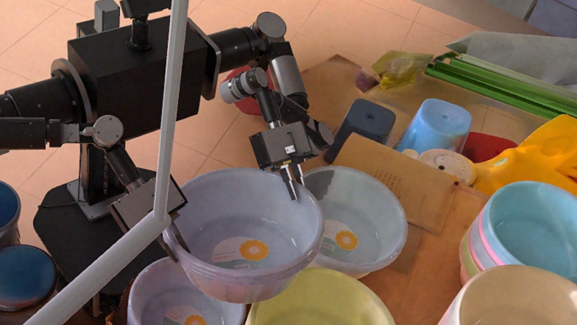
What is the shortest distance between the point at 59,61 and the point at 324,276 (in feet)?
2.838

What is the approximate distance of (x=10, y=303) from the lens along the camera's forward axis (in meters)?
2.053

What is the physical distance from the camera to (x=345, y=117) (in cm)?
320.5

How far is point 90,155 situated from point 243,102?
3.379ft

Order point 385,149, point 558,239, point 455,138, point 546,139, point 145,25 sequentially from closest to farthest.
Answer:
point 145,25
point 558,239
point 385,149
point 546,139
point 455,138

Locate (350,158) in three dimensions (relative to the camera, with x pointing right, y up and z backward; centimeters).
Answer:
(21.2, 1.5, -229.9)

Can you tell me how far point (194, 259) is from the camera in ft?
4.552

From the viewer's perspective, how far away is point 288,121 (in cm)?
176.0

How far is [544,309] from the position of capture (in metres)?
1.685

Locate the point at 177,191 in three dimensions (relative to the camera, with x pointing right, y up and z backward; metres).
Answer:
(-0.236, -0.062, -1.422)

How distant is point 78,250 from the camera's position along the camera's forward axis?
2.300 metres

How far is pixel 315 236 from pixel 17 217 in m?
1.195

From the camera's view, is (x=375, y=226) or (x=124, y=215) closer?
(x=124, y=215)

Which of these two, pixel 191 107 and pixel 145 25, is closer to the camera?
pixel 145 25

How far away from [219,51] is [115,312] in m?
0.855

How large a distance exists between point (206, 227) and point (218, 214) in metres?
0.045

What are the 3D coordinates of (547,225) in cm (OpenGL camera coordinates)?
(75.8, -18.3, -197.1)

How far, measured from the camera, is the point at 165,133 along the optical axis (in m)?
0.543

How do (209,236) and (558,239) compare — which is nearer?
(209,236)

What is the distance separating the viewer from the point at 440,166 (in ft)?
8.289

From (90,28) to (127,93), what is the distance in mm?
339

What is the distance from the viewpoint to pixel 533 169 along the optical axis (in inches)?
108.17

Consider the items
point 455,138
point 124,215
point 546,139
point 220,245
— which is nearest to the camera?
point 124,215
